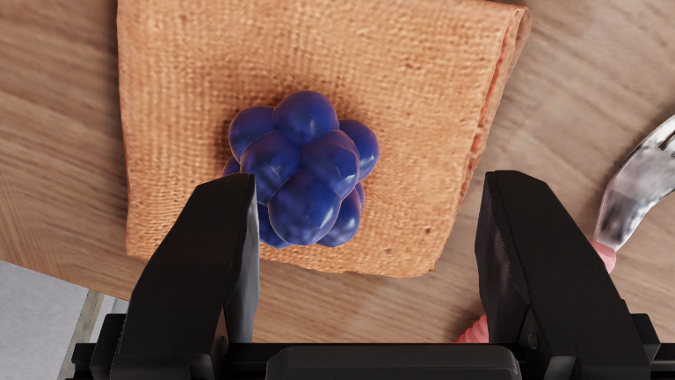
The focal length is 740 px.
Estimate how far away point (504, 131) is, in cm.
22.4
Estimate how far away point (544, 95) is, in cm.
21.6
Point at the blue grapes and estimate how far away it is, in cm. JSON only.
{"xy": [301, 201], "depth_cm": 18.9}
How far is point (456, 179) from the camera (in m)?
0.23
